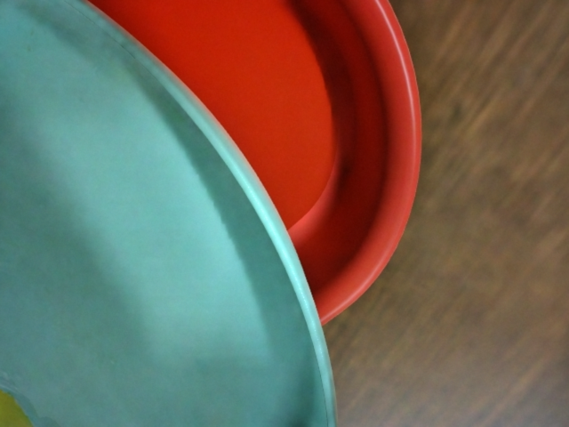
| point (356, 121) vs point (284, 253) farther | Point (356, 121). |
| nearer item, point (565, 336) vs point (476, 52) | Point (476, 52). |
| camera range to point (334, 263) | 116 millimeters. |
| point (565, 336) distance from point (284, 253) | 80 millimeters. |
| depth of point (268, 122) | 118 millimeters. |
